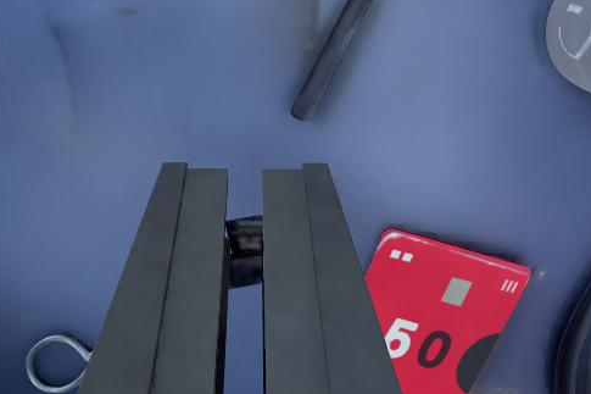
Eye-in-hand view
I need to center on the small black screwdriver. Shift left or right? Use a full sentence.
The lateral correction needed for the small black screwdriver is to the right.
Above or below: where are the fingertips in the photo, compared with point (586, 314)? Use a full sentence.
In the photo, the fingertips are above point (586, 314).
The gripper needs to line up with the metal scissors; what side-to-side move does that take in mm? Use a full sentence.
The left/right displacement of the metal scissors relative to the tool tip is 63 mm to the left.
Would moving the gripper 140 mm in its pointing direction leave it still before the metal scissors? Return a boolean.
false
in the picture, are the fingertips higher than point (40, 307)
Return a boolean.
True.
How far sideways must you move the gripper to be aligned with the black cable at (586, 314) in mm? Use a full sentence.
For the fingers to line up with the black cable at (586, 314), the hand should shift 122 mm to the right.
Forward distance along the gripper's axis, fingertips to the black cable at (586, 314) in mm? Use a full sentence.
The along-axis distance from the fingertips to the black cable at (586, 314) works out to 60 mm.
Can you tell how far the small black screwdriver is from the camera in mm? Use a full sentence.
The z-distance from the camera to the small black screwdriver is 189 mm.
